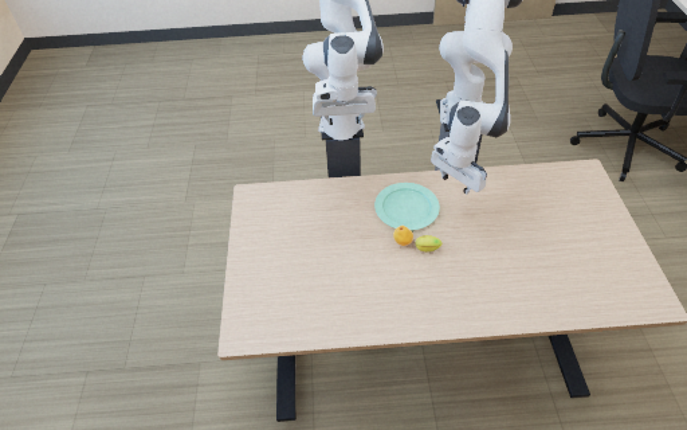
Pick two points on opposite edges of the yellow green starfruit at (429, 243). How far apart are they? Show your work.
Actual size ≈ 9.5 cm
Edges: (415, 243), (442, 243)
Size in the image = 442 - 415 = 27 px
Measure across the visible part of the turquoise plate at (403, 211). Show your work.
Actual size ≈ 24.8 cm
Edges: (374, 206), (439, 206)
Size in the image = 439 - 374 = 65 px
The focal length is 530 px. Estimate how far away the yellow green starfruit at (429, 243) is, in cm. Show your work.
Depth = focal length · actual size / size in the image = 530 · 9.5 / 27 = 186.5 cm
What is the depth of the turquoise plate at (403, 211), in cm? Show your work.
Depth = focal length · actual size / size in the image = 530 · 24.8 / 65 = 202.2 cm
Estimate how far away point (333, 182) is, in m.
2.15
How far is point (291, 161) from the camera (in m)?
3.24
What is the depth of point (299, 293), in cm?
180.4
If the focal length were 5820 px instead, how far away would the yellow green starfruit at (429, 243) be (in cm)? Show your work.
Depth = focal length · actual size / size in the image = 5820 · 9.5 / 27 = 2047.8 cm
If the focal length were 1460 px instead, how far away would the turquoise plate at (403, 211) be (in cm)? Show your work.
Depth = focal length · actual size / size in the image = 1460 · 24.8 / 65 = 557.0 cm
